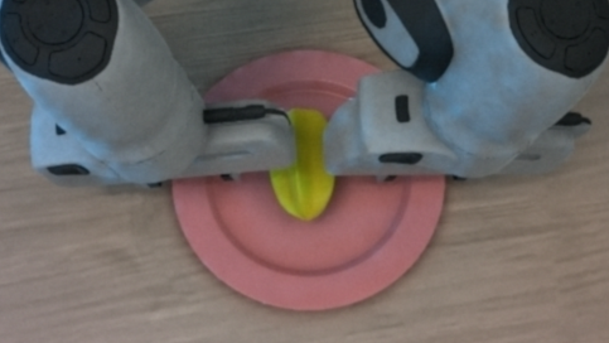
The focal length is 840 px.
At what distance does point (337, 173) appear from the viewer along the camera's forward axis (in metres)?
0.689

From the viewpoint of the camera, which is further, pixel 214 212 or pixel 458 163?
pixel 214 212

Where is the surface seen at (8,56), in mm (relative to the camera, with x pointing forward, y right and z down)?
(474, -166, -65)

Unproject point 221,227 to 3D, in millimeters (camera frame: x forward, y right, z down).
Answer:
(749, -74, 50)

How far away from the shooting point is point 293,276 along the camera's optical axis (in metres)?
0.734

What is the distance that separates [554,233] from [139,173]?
38.3 centimetres

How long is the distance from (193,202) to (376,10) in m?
0.278

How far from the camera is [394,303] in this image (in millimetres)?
740

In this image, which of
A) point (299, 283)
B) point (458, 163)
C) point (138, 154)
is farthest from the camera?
point (299, 283)

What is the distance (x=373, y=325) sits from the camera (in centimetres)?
73.4

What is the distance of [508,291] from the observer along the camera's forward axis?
0.744m

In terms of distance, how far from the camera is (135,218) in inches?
30.03

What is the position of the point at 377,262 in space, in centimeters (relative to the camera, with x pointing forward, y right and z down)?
(73.7, 6.4, 8.0)

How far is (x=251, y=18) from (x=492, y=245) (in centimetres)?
31.6

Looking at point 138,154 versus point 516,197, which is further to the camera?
point 516,197

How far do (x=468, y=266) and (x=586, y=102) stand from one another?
0.199m

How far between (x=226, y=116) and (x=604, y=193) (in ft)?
1.222

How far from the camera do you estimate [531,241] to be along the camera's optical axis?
758 millimetres

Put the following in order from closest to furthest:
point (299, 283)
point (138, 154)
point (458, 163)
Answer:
point (138, 154) < point (458, 163) < point (299, 283)

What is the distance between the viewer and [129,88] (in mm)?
496

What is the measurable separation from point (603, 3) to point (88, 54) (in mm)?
297

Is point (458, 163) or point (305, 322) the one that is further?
point (305, 322)

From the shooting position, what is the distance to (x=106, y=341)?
72.8 cm
